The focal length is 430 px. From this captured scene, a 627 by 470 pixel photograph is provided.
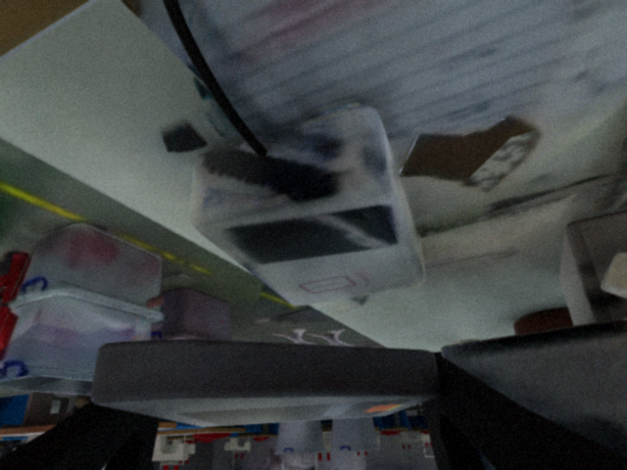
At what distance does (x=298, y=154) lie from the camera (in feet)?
0.445

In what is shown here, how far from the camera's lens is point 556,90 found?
138mm

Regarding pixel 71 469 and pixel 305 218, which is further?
pixel 305 218

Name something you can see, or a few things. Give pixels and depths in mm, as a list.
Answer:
- white electronic gadget [334, 187]: 128 mm
- brown card scrap [453, 160]: 170 mm
- flat grey gadget [231, 369]: 76 mm

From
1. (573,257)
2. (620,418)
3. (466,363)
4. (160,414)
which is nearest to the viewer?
(160,414)

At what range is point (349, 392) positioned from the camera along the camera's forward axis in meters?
0.084

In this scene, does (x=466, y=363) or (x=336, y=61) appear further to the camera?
(x=466, y=363)

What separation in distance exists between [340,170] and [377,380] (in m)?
0.063

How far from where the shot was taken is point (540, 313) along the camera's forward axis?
0.387 m

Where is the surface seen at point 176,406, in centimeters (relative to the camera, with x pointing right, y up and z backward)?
(-2.6, -3.3, -8.2)

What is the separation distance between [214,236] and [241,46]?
0.212ft

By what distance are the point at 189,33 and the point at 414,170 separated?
103 millimetres

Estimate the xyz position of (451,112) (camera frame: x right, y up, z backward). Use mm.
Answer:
(47, 42, -145)

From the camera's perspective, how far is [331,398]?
0.084 metres

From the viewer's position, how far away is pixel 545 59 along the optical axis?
0.126 m

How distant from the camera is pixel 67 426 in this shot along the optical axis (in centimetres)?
7.4

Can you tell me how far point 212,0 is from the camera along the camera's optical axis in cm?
10.4

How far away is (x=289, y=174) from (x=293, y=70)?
3.1 centimetres
